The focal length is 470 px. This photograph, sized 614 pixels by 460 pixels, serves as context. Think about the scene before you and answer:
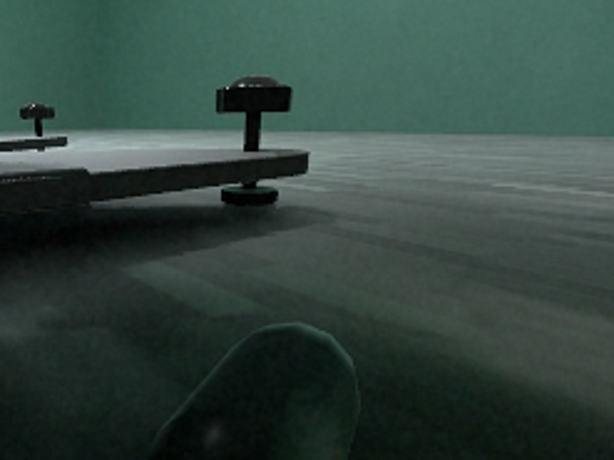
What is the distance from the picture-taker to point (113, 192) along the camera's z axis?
26.8 cm

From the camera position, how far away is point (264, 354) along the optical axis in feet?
0.315

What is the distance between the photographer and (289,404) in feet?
0.267

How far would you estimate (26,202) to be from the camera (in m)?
0.223

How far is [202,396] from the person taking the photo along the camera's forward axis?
0.080 m

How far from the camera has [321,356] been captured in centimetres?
10.1

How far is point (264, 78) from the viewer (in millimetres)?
408

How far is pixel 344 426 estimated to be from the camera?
0.092 meters

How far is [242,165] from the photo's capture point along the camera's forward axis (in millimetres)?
357
